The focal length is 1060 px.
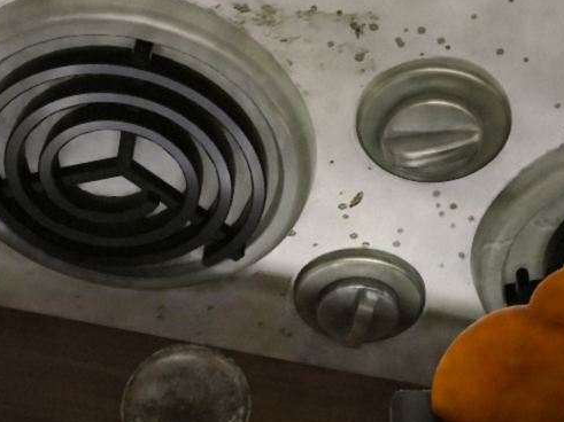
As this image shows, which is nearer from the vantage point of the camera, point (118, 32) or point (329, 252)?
point (118, 32)

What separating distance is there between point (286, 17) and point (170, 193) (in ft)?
0.27

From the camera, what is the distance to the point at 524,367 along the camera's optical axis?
0.466 feet

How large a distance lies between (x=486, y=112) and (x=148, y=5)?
0.12 meters

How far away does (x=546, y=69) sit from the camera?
0.35m

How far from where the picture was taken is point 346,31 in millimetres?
343

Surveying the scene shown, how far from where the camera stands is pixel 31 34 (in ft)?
1.11

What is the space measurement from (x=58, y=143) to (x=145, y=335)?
12.3 centimetres

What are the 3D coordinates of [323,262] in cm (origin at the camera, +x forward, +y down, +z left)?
(41.4, 2.0, -1.6)

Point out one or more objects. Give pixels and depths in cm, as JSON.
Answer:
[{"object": "hanging oval utensil", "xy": [194, 409], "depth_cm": 36.7}, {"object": "hob knob", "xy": [449, 145], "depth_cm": 34.9}]

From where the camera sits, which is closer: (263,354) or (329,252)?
(329,252)

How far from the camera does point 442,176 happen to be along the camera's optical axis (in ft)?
1.21

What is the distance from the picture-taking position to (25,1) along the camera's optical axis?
0.34 meters

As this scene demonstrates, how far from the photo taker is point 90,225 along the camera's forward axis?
397mm

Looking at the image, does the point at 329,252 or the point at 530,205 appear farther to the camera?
the point at 329,252

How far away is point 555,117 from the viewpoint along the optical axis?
36.1 centimetres

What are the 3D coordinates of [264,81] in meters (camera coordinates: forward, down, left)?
(0.348, -0.042, 0.006)

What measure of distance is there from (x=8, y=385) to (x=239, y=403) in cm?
11.2
